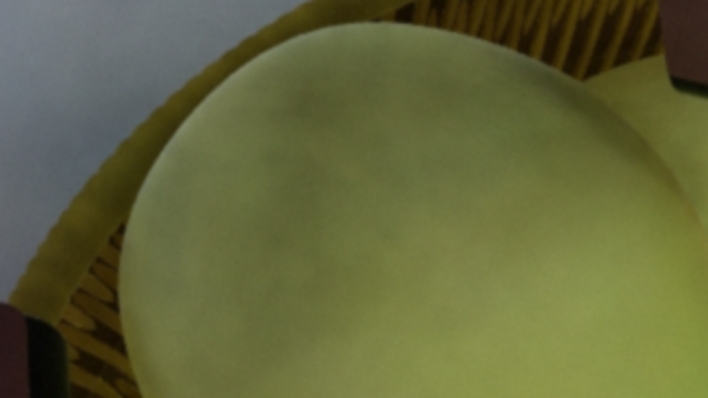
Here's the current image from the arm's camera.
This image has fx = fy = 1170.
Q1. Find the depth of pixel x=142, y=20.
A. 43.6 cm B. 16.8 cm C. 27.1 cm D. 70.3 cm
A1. C

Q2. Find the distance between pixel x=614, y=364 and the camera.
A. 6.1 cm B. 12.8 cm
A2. B

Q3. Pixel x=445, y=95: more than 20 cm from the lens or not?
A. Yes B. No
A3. B

